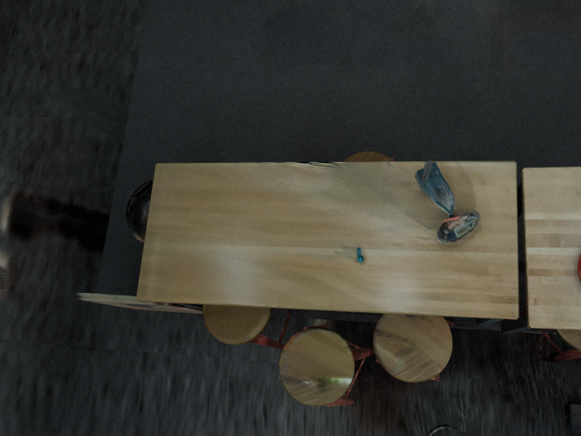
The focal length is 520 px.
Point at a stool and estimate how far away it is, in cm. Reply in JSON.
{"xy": [424, 347], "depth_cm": 219.6}
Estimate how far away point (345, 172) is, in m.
2.110
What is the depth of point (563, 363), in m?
2.661
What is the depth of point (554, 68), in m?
3.068
